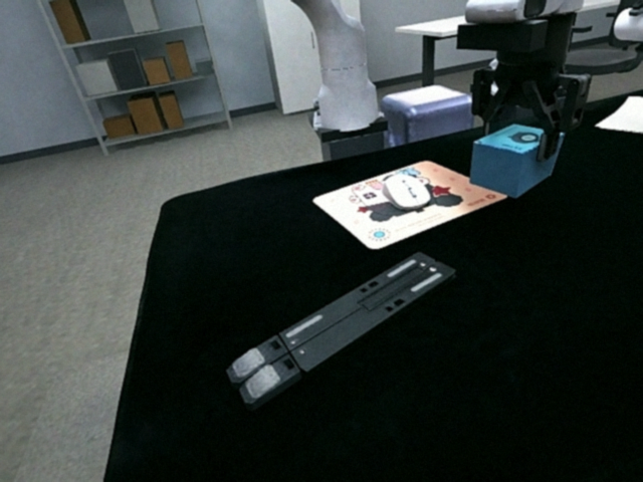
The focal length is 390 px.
By my estimate, the small blue box at pixel 499,153 is 19.9 inches from the camera.
Seen from the camera, of the white mouse at pixel 399,192 and the black folded laptop stand at pixel 347,321 the further one is the white mouse.
Along the camera's viewing axis, the cartoon mousepad at pixel 371,218 is 24.6 inches out.
Seen from the camera, the spot at pixel 371,158 lies at a depth of 33.2 inches.
The nearer to the camera, of the spot at pixel 435,259 and the spot at pixel 374,334, is the spot at pixel 374,334.
The photo places the spot at pixel 433,477 at a depth of 11.6 inches.
The straight-line distance between the small blue box at pixel 499,153 and the black folded laptop stand at pixel 347,321 is 11.6 inches.
